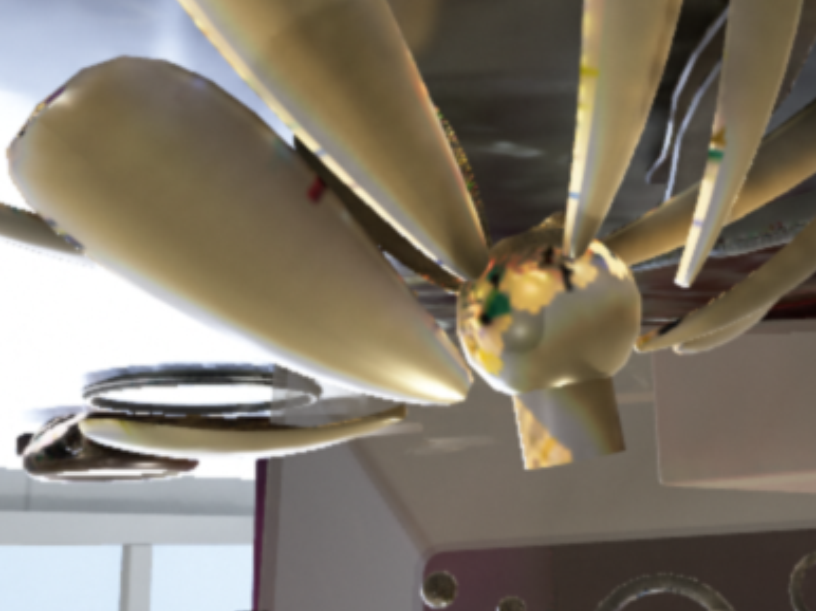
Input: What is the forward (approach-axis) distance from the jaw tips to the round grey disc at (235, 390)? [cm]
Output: 11.7 centimeters.
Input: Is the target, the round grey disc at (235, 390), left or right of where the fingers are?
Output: Left.
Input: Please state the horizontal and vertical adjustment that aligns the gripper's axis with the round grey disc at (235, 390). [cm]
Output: 6.4 centimeters to the left, 5.5 centimeters down.
